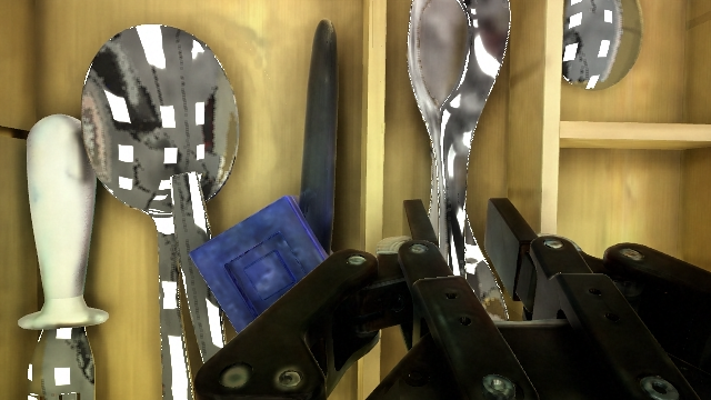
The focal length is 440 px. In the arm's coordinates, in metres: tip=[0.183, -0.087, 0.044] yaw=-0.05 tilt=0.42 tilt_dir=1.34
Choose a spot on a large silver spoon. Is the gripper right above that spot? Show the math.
Large silver spoon: pixel (127, 119)
Spot straight below the gripper: (442, 223)
Gap right in the picture ≈ -0.129 m
Gap up in the picture ≈ 0.045 m
Picture right, in the arm's axes = (cos(yaw), sin(yaw)) = (cos(-0.05), sin(-0.05)) = (0.999, -0.050)
Picture up, in the arm's axes = (-sin(yaw), cos(yaw)) = (0.050, 0.999)
Move = gap right · picture right + gap up · picture up = -0.129 · (0.999, -0.050) + 0.045 · (0.050, 0.999) = (-0.127, 0.051) m
Target = tip + move = (0.183, -0.087) + (-0.127, 0.051) = (0.056, -0.036) m
Length of the move = √((-0.127)² + 0.051²) = 0.137 m
Lined up (within 0.02 m)? 0.137 ≥ 0.02, so no
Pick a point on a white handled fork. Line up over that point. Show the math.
White handled fork: pixel (48, 167)
Spot straight below the gripper: (442, 223)
Gap right in the picture ≈ -0.156 m
Gap up in the picture ≈ 0.024 m
Picture right, in the arm's axes = (cos(yaw), sin(yaw)) = (cos(-0.05), sin(-0.05)) = (0.999, -0.050)
Picture up, in the arm's axes = (-sin(yaw), cos(yaw)) = (0.050, 0.999)
Move = gap right · picture right + gap up · picture up = -0.156 · (0.999, -0.050) + 0.024 · (0.050, 0.999) = (-0.155, 0.032) m
Target = tip + move = (0.183, -0.087) + (-0.155, 0.032) = (0.028, -0.055) m
Length of the move = √((-0.155)² + 0.032²) = 0.158 m
Lined up before moving (within 0.02 m)? 0.158 ≥ 0.02, so no
